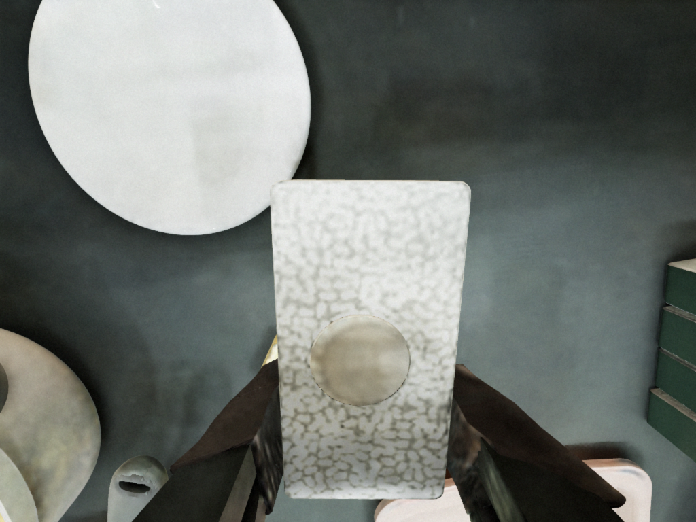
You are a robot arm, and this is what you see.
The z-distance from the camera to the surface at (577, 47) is 13.3 cm.
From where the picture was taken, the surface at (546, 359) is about 16.8 cm away.
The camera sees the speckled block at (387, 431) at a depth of 7.2 cm.
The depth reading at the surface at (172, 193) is 13.5 cm.
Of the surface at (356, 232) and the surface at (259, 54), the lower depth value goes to the surface at (356, 232).
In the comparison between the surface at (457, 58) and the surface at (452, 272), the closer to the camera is the surface at (452, 272).
